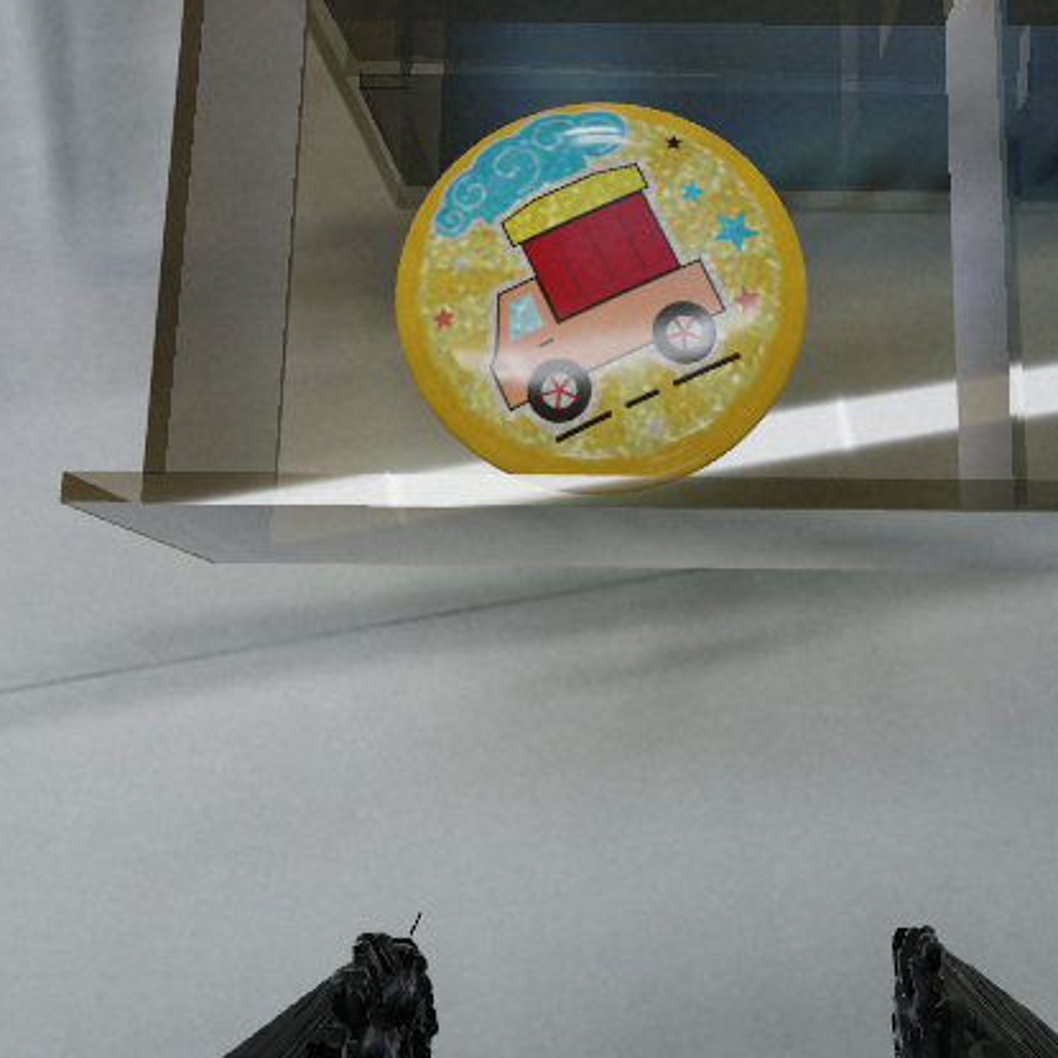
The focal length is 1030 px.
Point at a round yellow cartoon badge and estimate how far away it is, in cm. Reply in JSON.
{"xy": [625, 243], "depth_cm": 10.4}
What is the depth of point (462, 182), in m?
0.11
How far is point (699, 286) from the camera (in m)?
0.10
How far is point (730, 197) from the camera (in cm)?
10.6
